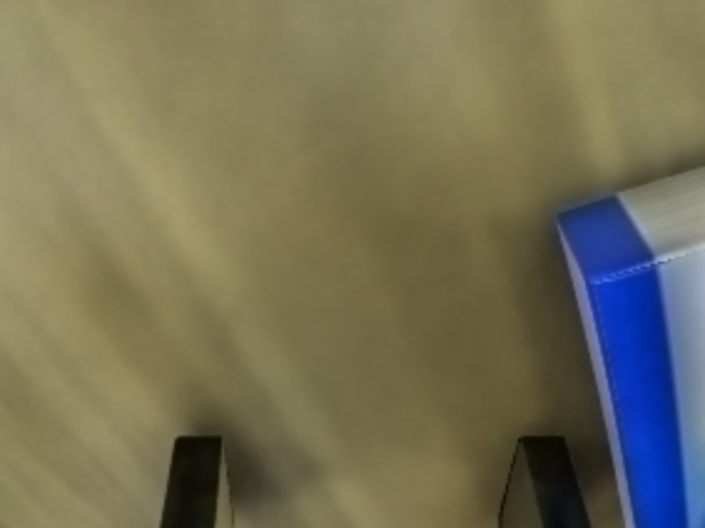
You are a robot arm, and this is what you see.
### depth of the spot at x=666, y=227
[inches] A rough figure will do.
3 inches

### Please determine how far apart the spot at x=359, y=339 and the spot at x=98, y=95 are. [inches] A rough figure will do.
2 inches

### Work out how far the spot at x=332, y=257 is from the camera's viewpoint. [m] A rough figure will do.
0.10 metres

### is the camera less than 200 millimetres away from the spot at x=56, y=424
yes

